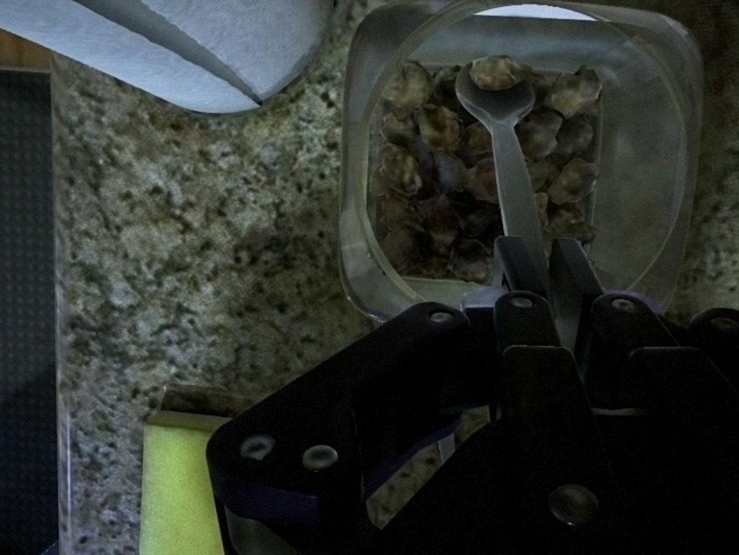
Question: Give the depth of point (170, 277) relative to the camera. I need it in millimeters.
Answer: 360 millimeters.

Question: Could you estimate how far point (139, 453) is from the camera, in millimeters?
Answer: 380 millimeters.

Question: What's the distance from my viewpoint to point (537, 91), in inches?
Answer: 10.9 inches.

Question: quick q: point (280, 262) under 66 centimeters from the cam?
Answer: Yes.

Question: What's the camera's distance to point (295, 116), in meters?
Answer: 0.339 meters.

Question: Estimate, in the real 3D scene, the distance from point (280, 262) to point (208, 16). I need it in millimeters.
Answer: 161 millimeters.

